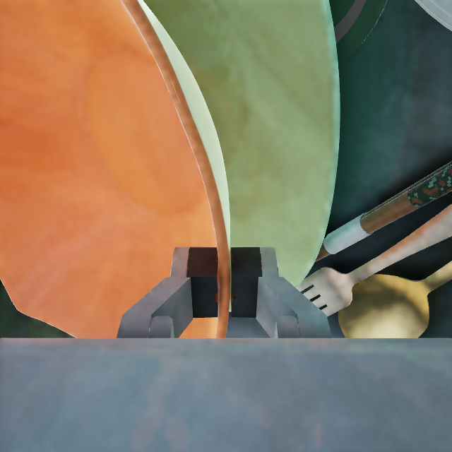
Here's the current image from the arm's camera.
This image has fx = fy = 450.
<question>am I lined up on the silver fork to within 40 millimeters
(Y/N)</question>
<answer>N</answer>
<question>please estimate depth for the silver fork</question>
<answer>approximately 234 millimeters</answer>
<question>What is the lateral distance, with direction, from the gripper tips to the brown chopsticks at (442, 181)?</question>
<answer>79 millimeters right</answer>
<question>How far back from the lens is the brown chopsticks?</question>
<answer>approximately 164 millimeters</answer>
